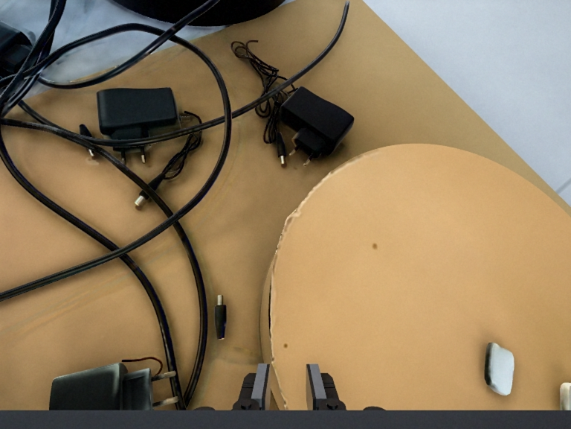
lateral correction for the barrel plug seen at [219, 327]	Left.
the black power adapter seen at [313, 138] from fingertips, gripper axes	Right 29 millimetres; up 171 millimetres; forward 186 millimetres.
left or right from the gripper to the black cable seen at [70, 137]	Left.
